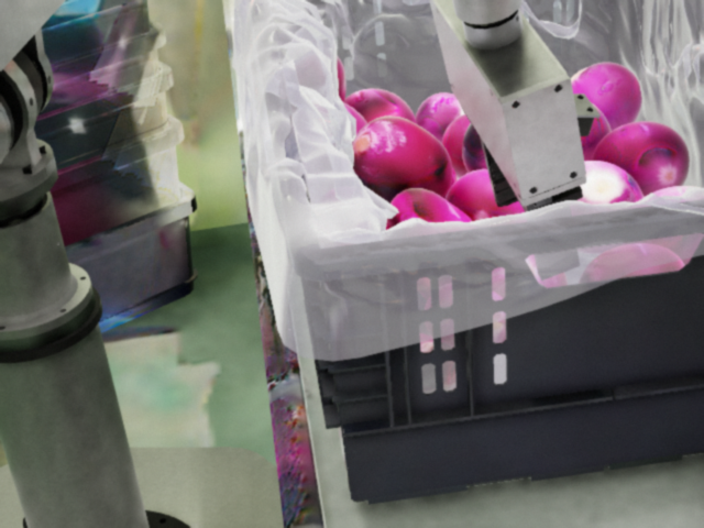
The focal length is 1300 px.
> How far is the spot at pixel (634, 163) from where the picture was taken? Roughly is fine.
1.1 m
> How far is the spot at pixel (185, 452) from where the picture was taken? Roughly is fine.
1.7 m
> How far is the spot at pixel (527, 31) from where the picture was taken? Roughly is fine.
0.8 m
